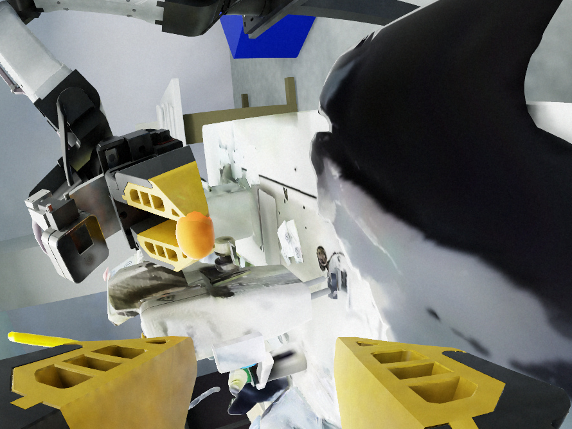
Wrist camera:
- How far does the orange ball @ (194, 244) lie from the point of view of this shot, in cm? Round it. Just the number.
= 19
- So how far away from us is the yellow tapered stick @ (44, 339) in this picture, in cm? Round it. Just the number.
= 25
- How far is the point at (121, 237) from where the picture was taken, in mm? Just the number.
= 1656
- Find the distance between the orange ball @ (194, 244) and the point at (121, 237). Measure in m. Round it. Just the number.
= 1.71
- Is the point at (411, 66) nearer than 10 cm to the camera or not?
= no
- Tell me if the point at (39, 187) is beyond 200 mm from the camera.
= yes
